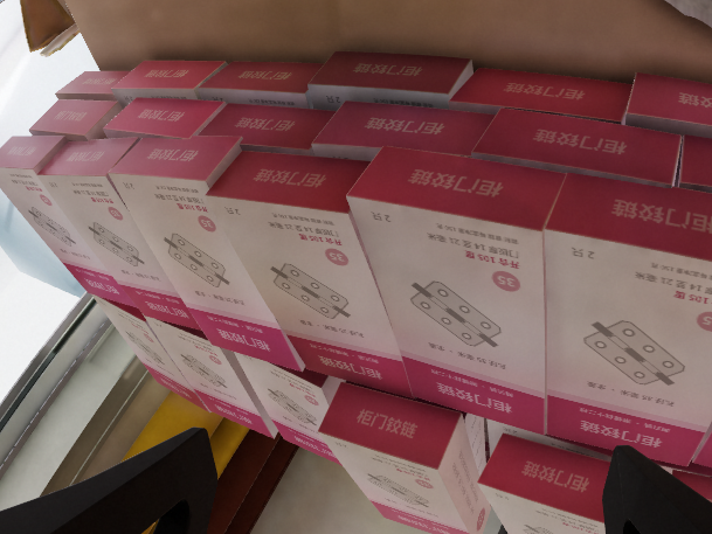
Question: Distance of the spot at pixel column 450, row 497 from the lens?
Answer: about 11.1 inches

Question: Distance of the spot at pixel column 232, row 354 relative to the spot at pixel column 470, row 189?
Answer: about 9.2 inches

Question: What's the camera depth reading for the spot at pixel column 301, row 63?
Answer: about 10.9 inches

